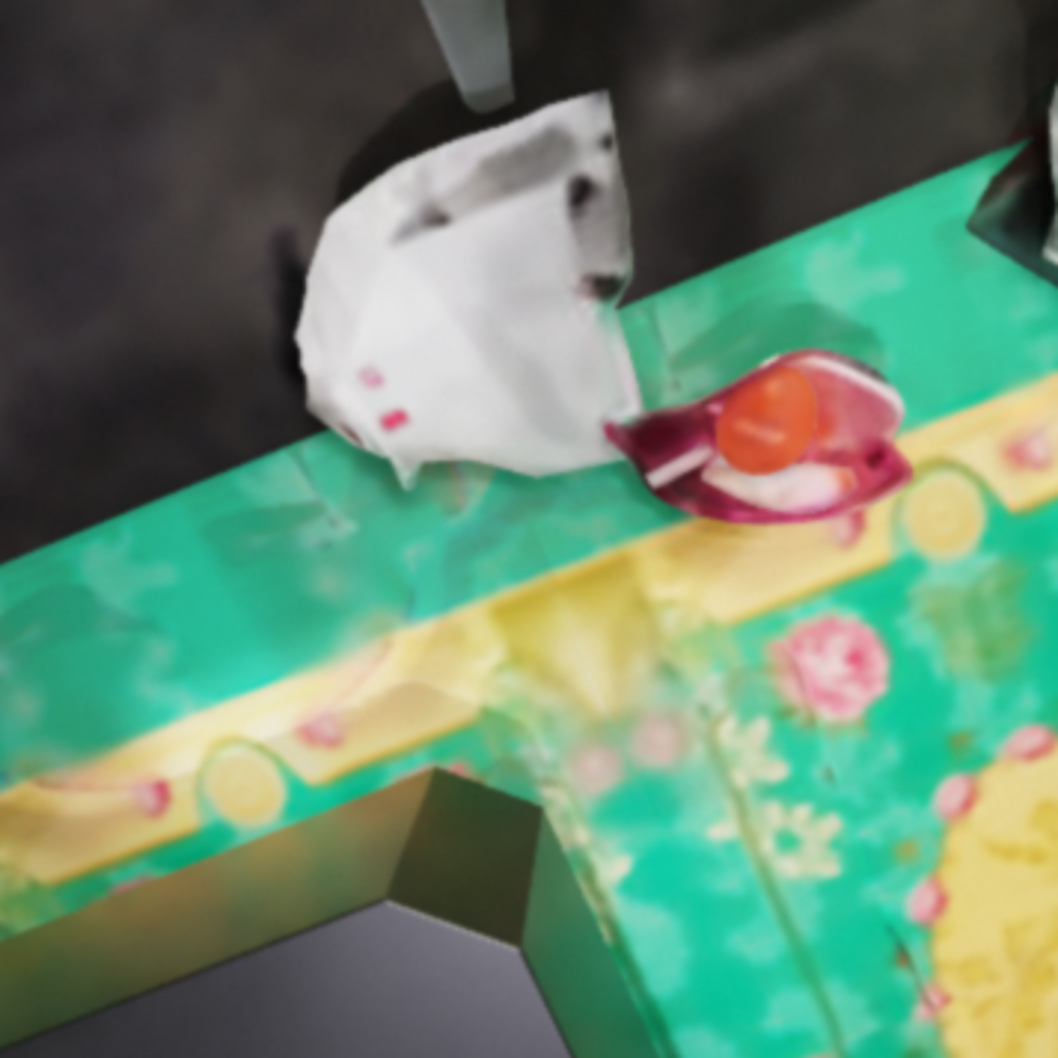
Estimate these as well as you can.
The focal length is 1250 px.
1. need width of the white plastic bag at (x=491, y=334)
(Unit: centimetres)
22.1
